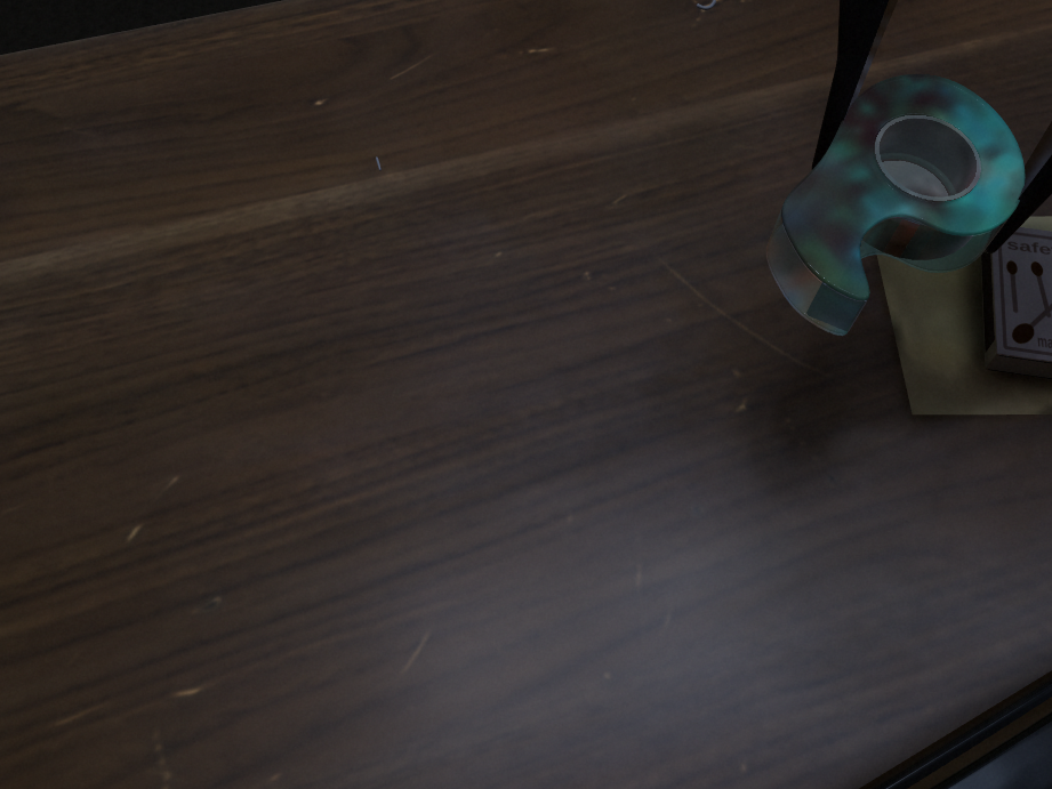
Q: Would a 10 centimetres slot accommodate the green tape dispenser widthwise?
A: yes
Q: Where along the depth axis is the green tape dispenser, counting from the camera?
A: 25.3 centimetres
